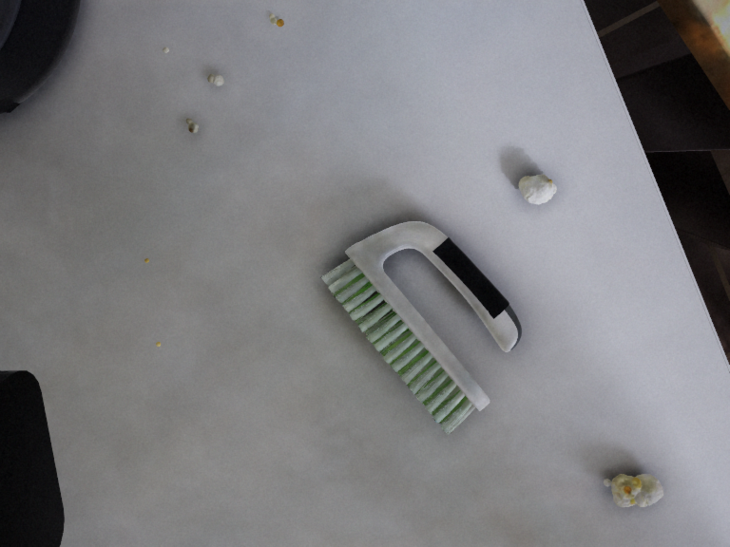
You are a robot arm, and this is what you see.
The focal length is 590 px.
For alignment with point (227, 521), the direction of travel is left.
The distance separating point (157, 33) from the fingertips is 286 mm.
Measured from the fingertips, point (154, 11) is 290 mm away.
